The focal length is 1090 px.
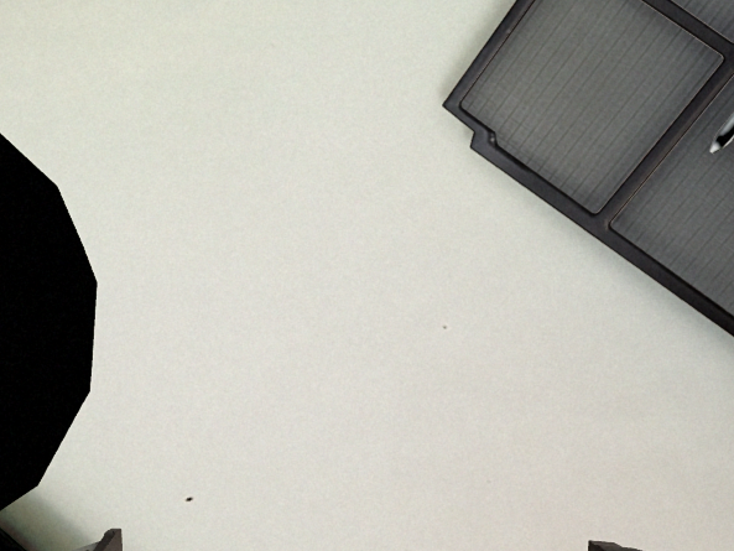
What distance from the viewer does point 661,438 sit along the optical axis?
0.389 m

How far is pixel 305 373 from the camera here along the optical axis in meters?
0.421

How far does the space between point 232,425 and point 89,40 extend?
0.160m

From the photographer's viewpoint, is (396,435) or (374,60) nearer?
(374,60)

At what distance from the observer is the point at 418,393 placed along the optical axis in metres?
0.410

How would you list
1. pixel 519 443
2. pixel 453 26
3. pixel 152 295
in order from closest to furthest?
pixel 453 26, pixel 519 443, pixel 152 295

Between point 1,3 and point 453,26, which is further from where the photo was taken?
point 1,3

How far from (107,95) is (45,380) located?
0.411 m

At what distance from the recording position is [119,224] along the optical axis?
42.9cm

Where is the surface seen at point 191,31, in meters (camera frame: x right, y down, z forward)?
(-0.065, -0.090, 0.402)

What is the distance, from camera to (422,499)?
420 millimetres

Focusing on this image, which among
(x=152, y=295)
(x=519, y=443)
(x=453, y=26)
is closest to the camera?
(x=453, y=26)

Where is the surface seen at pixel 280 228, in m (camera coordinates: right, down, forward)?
(-0.033, -0.018, 0.410)

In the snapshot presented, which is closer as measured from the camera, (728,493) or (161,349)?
(728,493)

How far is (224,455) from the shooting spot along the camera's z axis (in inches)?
17.32

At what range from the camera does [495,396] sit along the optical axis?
0.402 metres

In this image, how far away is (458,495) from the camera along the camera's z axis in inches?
16.35

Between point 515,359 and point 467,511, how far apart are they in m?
0.064

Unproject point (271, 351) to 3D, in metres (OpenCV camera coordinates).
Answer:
(-0.037, 0.029, 0.423)

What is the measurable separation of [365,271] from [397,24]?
0.090 metres

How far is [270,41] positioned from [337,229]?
0.238 feet

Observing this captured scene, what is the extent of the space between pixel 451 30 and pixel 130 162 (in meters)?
0.135

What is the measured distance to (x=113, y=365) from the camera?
17.52 inches
